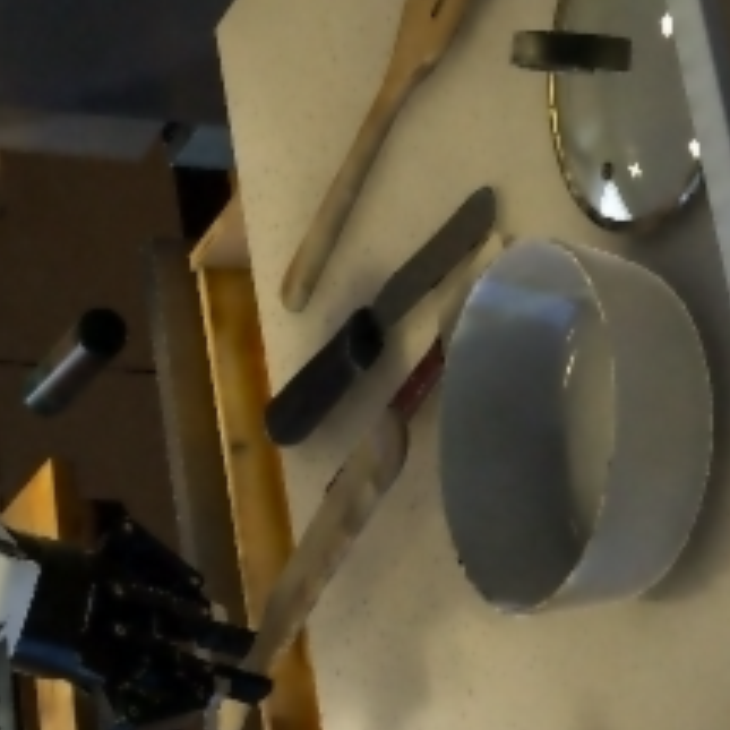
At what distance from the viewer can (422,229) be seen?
6.022 ft

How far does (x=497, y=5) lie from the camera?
1.772 m

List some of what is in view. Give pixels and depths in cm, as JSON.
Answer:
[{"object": "grey bowl", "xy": [534, 395], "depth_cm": 166.7}]

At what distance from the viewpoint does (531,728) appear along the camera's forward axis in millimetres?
1689

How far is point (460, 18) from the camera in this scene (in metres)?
1.794

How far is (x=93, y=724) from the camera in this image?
7.670ft

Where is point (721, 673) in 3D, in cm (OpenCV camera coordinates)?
(16.1, 13.9, 153.0)

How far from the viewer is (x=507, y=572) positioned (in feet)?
5.336

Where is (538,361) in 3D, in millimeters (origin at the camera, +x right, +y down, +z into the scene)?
(85, -2, 1662)

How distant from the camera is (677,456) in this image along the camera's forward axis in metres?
1.520

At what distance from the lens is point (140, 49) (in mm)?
2129
